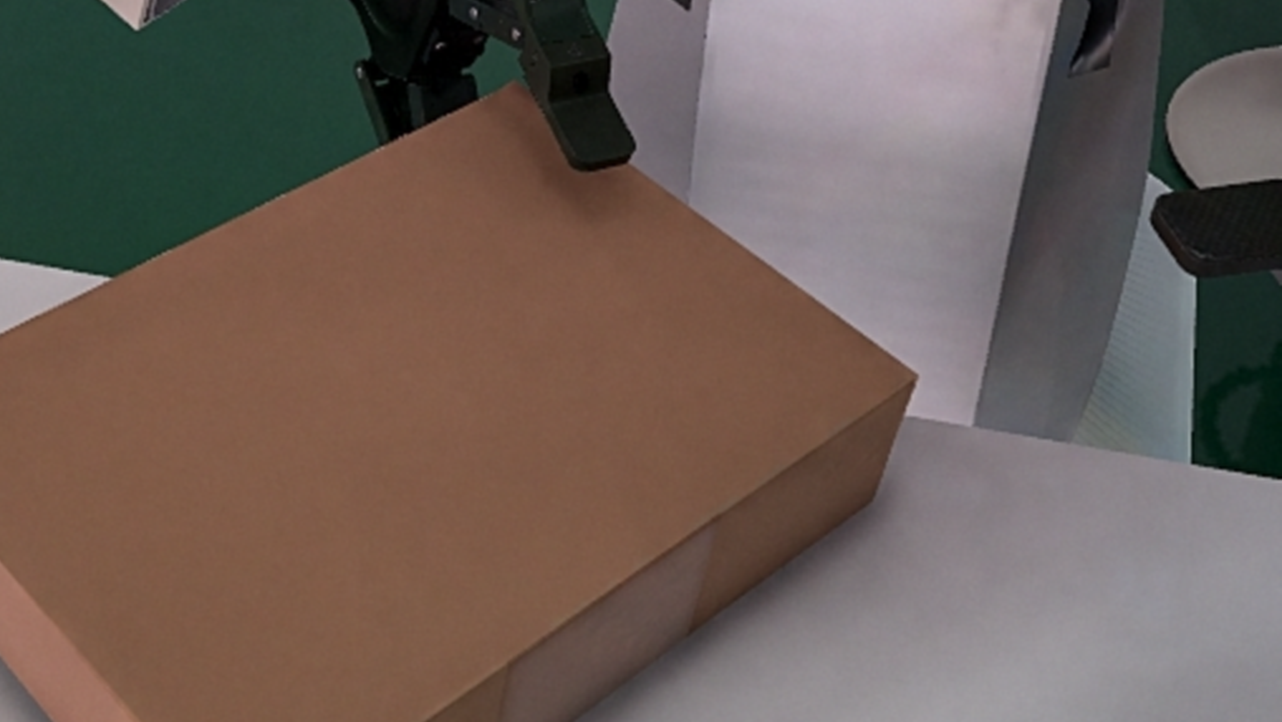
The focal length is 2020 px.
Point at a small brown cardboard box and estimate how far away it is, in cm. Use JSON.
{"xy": [238, 430], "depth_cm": 55.0}
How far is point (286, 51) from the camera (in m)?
2.073
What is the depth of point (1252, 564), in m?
0.599
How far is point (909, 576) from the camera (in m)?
0.593
